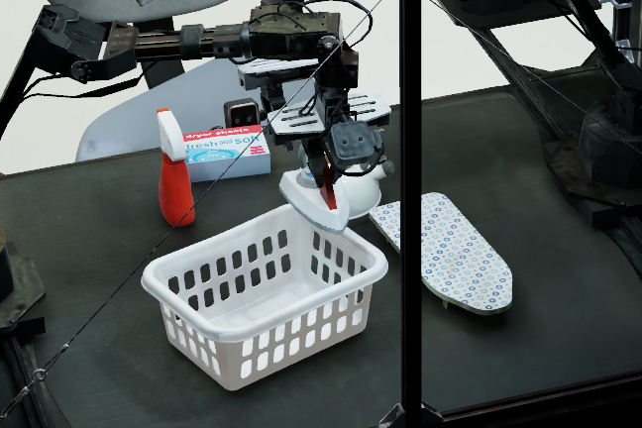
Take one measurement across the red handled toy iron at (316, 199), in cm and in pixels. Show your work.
Physical size ~ 6.9 cm
Edges: (299, 213), (341, 181)
Size in pixels = sqrt((341 - 299)**2 + (213 - 181)**2) = 53 px
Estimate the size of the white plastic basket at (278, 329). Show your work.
Physical size ~ 28.9 cm
Edges: (168, 337), (370, 243)
Size in pixels = sqrt((370 - 168)**2 + (337 - 243)**2) = 223 px
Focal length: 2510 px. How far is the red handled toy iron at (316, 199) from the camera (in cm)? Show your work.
Depth = focal length * physical size / size in pixels = 2510 * 6.9 / 53 = 326.8 cm
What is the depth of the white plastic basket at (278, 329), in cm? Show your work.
Depth = focal length * physical size / size in pixels = 2510 * 28.9 / 223 = 325.3 cm
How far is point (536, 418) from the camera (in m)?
3.097
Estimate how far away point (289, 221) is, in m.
3.306
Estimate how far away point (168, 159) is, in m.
3.430
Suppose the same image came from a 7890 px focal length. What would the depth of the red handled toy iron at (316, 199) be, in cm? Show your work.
Depth = focal length * physical size / size in pixels = 7890 * 6.9 / 53 = 1027.2 cm
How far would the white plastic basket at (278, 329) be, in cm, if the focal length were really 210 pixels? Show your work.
Depth = focal length * physical size / size in pixels = 210 * 28.9 / 223 = 27.2 cm
